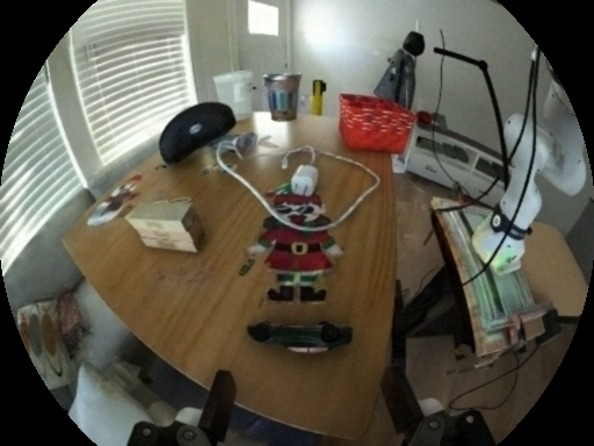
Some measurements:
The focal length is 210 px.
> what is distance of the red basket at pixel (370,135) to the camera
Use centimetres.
32.4 centimetres
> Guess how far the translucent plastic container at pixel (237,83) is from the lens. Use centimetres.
42.7 centimetres
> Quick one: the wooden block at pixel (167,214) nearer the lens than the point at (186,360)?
no
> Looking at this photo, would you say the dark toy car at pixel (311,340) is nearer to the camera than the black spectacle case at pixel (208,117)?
yes
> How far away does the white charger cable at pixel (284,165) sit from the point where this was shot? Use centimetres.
28.5 centimetres
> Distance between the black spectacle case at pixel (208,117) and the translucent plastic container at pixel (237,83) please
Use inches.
8.1 inches
